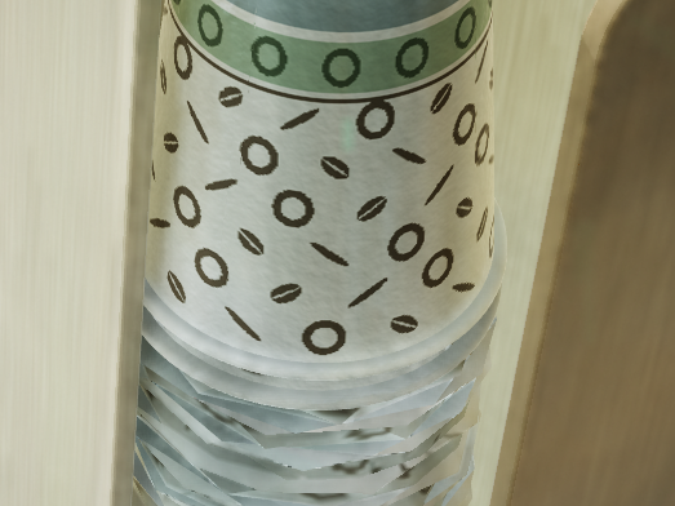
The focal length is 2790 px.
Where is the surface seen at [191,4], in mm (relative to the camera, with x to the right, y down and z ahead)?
(-29, -50, 563)

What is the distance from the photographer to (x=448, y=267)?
1.972 ft

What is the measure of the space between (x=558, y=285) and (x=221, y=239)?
72 millimetres

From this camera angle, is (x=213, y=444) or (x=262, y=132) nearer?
(x=262, y=132)

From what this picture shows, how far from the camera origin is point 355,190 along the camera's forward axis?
57.3 centimetres

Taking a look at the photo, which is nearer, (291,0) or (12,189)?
(291,0)

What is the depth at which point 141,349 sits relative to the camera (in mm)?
629

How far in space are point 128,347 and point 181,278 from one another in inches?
1.05

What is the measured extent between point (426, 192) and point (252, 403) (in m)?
0.069

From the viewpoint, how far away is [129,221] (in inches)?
23.31

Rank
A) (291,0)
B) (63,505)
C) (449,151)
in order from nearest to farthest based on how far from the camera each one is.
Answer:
1. (291,0)
2. (449,151)
3. (63,505)

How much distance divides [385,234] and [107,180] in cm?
6.0

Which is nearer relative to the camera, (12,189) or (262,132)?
(262,132)

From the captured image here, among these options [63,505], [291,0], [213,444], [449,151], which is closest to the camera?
[291,0]

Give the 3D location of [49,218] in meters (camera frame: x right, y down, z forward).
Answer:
(-0.064, -0.008, 0.622)

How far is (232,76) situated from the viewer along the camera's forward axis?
0.562m

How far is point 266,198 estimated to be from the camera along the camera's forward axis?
576 millimetres

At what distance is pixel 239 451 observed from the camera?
2.043 ft

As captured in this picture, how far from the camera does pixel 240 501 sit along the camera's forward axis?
0.635 m

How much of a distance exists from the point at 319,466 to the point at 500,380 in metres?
0.090

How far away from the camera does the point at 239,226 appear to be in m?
0.583

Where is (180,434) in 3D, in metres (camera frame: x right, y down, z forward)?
(-0.036, 0.041, 0.634)
